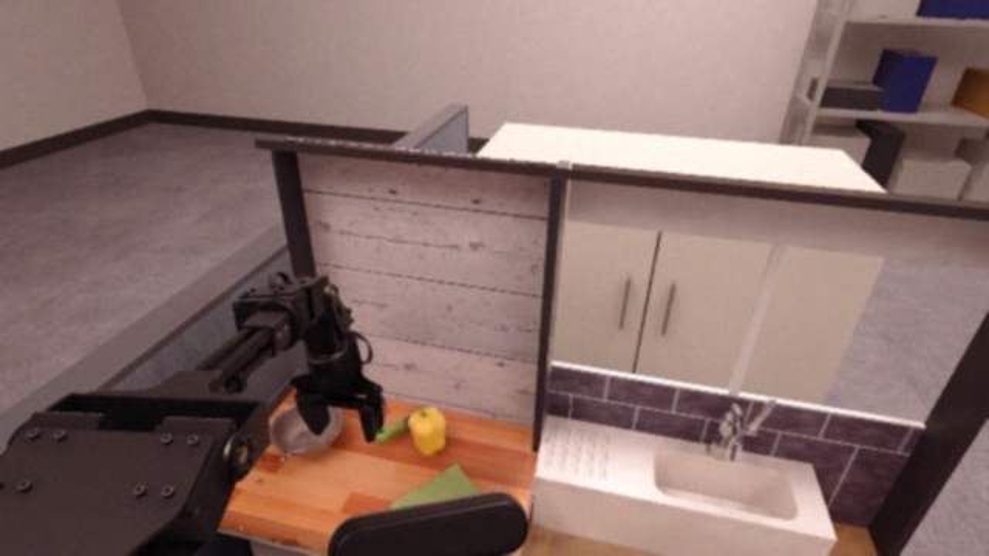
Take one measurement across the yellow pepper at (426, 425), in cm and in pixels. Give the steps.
Actual span ≈ 6.4 cm
Endpoints: (426, 407), (426, 455)
Span in the image = 455 − 407 = 48 px
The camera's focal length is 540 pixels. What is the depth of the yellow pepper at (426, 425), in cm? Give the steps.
Distance from the camera = focal length × actual span / span in the image = 540 × 6.4 / 48 = 72.0 cm
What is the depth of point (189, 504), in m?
0.227
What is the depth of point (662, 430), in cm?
75.4
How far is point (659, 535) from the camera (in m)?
0.693
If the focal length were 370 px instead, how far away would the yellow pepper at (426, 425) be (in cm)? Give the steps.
Distance from the camera = focal length × actual span / span in the image = 370 × 6.4 / 48 = 49.3 cm
